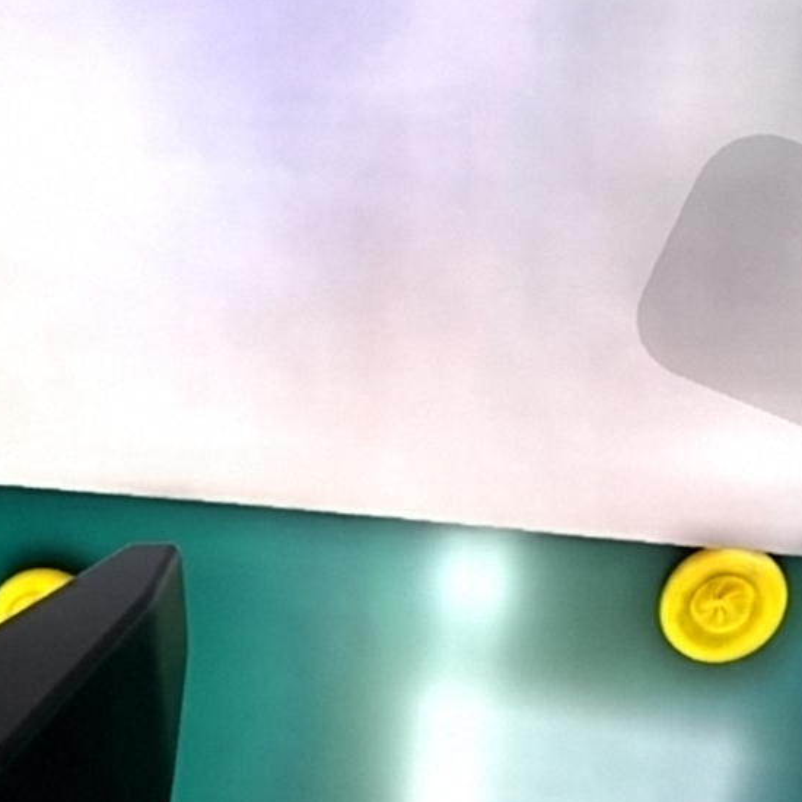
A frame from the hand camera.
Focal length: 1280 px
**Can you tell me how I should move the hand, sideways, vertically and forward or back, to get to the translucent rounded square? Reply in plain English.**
In the end effector's own frame, reaching the translucent rounded square takes a move of 45 mm right, 9 mm up and 77 mm forward.

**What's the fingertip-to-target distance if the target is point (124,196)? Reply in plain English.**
From the fingertips, the distance to point (124,196) comes to 105 mm.

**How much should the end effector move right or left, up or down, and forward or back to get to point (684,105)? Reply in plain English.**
From the current fingertip position, point (684,105) is reached by moving 32 mm right, 30 mm up and 81 mm forward.

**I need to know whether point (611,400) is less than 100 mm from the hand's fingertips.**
Yes

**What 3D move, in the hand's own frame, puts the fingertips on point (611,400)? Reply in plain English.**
The TCP reaches point (611,400) after a tool-frame translation of 25 mm right, 12 mm down and 80 mm forward.

